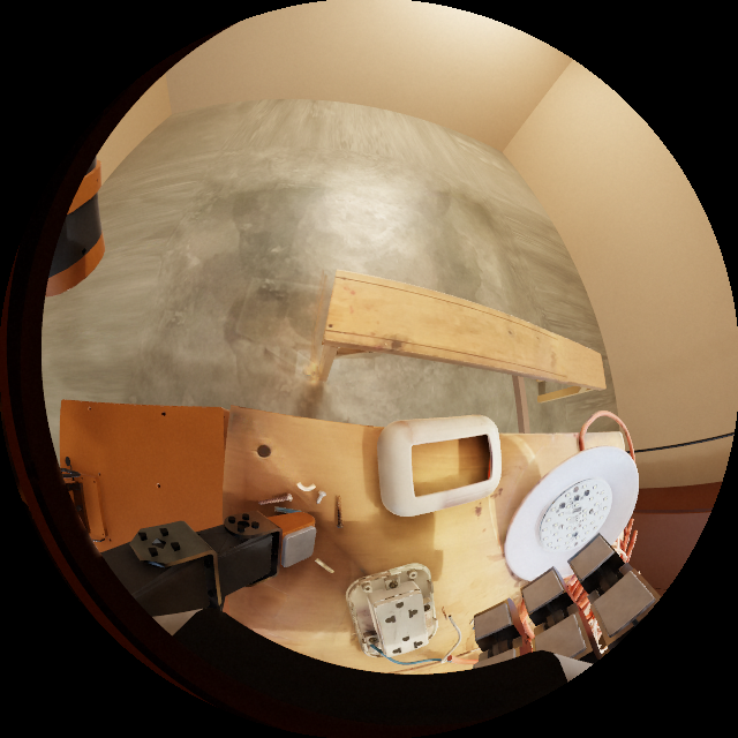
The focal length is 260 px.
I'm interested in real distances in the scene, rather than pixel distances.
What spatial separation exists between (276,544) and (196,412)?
20.36 inches

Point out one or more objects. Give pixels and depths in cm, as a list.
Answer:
- white socket outlet (386, 602): 11.9 cm
- white outlet cover plate (399, 492): 14.6 cm

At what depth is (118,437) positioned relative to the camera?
1.331ft

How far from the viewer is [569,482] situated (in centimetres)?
15.7

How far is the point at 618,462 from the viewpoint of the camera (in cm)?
13.7

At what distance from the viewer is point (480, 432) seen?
16.8 centimetres

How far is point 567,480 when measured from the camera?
157mm

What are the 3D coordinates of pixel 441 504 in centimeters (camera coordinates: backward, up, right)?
(-15.0, -9.1, 4.8)

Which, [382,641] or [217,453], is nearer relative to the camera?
[382,641]

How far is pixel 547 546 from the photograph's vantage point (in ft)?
0.518

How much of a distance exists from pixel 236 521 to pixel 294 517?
40 millimetres

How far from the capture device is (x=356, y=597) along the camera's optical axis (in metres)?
0.130

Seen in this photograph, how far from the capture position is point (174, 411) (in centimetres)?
47.3

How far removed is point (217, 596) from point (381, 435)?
0.136m

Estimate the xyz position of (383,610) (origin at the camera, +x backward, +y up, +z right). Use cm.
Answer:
(-11.6, -16.1, 1.0)

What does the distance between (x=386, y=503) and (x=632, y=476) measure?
0.234 meters

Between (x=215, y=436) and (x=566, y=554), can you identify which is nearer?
(x=566, y=554)

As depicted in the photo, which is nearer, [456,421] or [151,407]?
[456,421]
